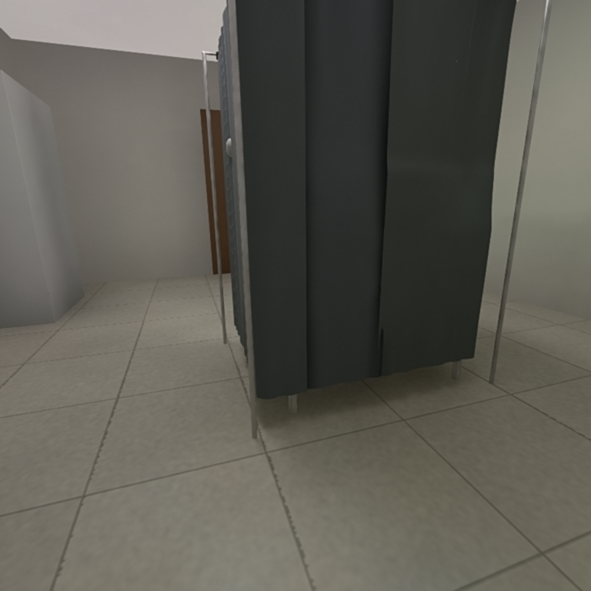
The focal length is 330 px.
### camera to pixel (227,128) distance pls
1.64 m

### which is deeper pixel (325,303) or pixel (38,385)
Pixel (38,385)

### distance from camera to pixel (455,378)?
1.74 m

### how far is pixel (222,343) from pixel (97,446) in real life
1.03 m

### What's the 3D distance pixel (38,385) to pixel (227,128)?
1.64 m

### Work out how far pixel (325,303) is from pixel (455,378).
0.91 m

### Which is farther from the spot the photo was taken from, pixel (222,343) or pixel (97,446)?
Pixel (222,343)

